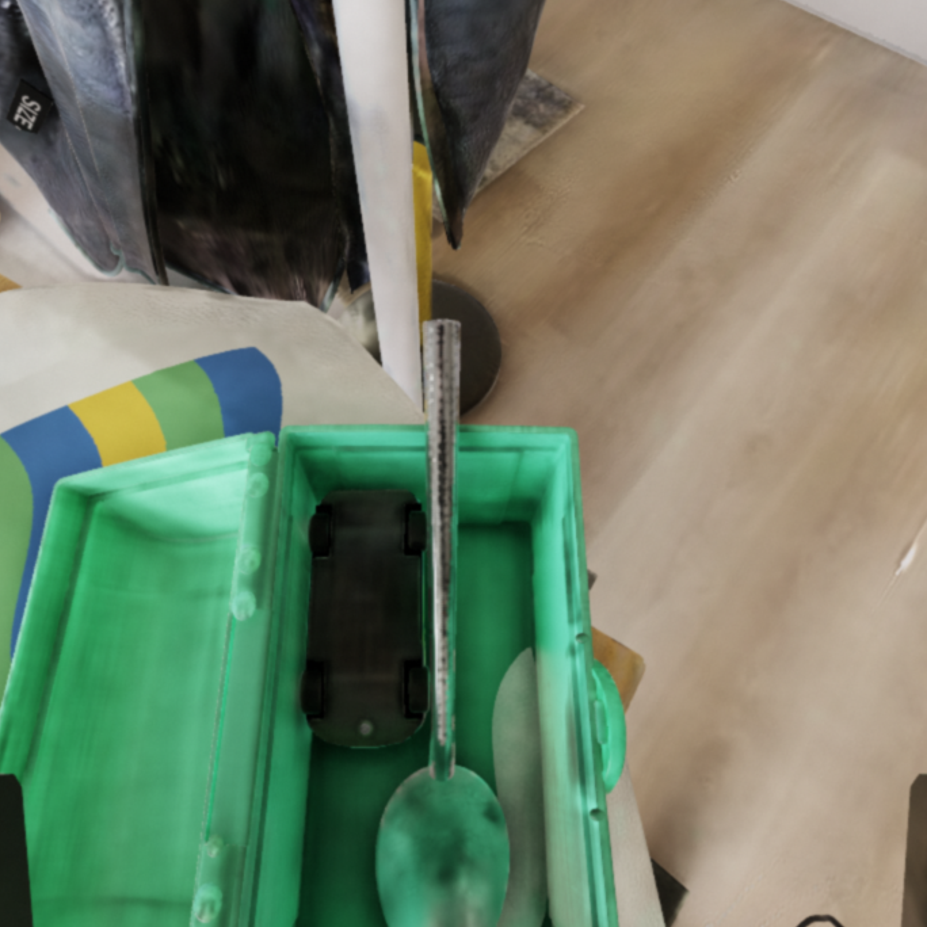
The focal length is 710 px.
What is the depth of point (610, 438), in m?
1.290
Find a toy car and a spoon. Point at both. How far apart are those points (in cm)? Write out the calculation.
Toy car: pixel (385, 568), depth ≈ 19.2 cm
Spoon: pixel (430, 866), depth ≈ 18.4 cm
Difference in the image plane ≈ 7.7 cm
Depth difference = 19.2 - 18.4 = 0.8 cm
Straight-line distance = √(difference in the image plane² + depth difference²) = √(7.7² + 0.8²) = 7.7 cm
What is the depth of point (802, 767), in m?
1.067
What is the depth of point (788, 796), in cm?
105.1
